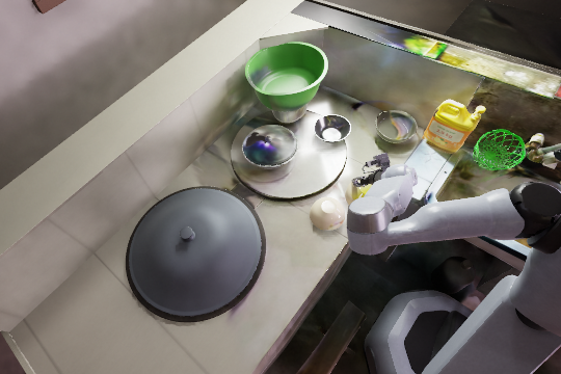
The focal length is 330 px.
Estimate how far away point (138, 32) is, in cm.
191.5
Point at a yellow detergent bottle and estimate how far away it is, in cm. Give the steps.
Location: (446, 135)
Edges: (433, 115), (466, 139)
Apparent size = √((466 - 433)² + (139 - 115)²) = 41 px
Real size ≈ 15.4 cm
Distance = focal length × real size / apparent size = 330 × 15.4 / 41 = 124.0 cm
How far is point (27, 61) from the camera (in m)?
1.556
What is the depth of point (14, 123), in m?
1.650
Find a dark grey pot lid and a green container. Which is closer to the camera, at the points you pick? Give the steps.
Dark grey pot lid: pixel (170, 268), depth ≈ 120.2 cm
Green container: pixel (295, 68), depth ≈ 158.4 cm
Depths: 120.2 < 158.4
Closer to the camera: dark grey pot lid
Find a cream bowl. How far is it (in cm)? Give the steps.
Location: (334, 213)
Edges: (309, 214), (344, 214)
Apparent size = 344 - 309 = 35 px
Real size ≈ 13.3 cm
Distance = focal length × real size / apparent size = 330 × 13.3 / 35 = 125.4 cm
